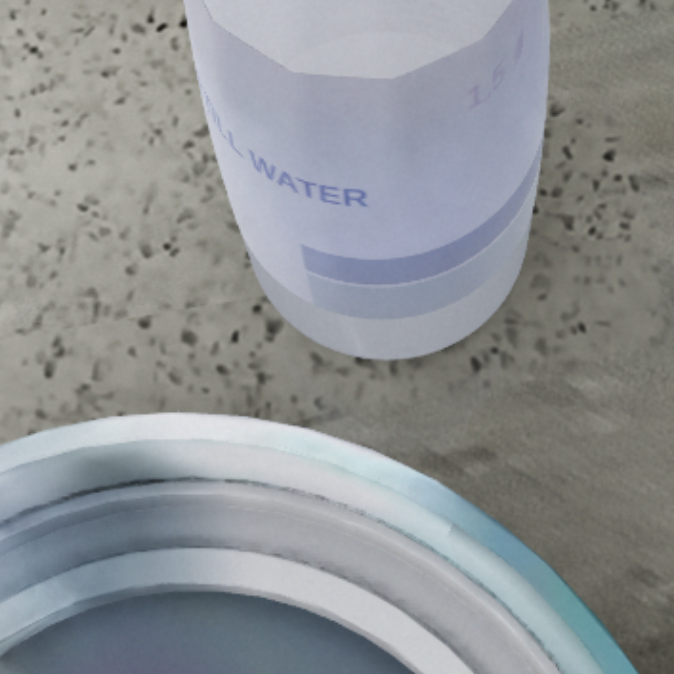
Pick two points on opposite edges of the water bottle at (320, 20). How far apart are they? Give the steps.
Physical size ≈ 6.2 cm
Edge pixels: (187, 25), (549, 14)
Apparent size = √((549 - 187)² + (25 - 14)²) = 362 px
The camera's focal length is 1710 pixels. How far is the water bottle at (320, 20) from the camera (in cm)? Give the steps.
Distance from the camera = focal length · physical size / apparent size = 1710 · 6.2 / 362 = 29.3 cm
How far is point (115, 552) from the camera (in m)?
0.366
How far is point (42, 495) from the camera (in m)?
0.362
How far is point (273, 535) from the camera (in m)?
0.364
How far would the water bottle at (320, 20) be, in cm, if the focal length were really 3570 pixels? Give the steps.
Distance from the camera = focal length · physical size / apparent size = 3570 · 6.2 / 362 = 61.1 cm
